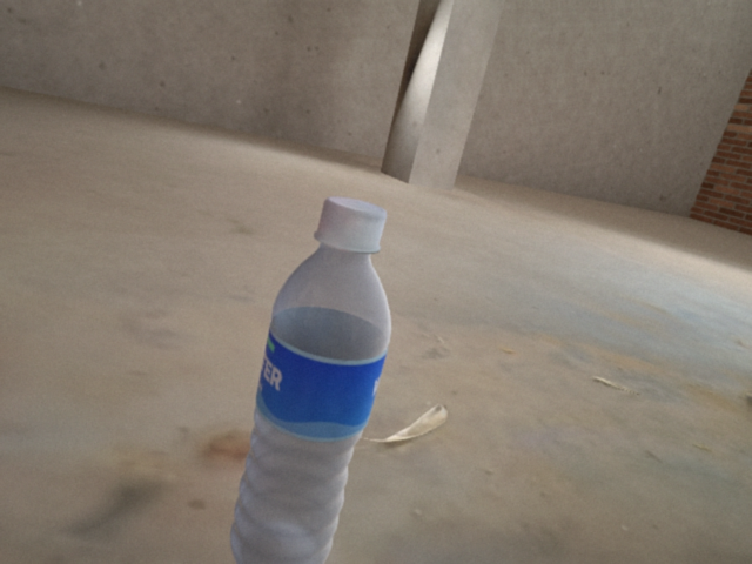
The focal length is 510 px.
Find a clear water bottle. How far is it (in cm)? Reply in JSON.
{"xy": [295, 502], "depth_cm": 27.4}
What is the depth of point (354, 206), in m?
0.24
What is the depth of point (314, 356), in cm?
24.6
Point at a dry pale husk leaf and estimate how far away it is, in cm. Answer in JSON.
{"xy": [423, 424], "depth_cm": 49.3}
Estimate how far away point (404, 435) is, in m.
0.47
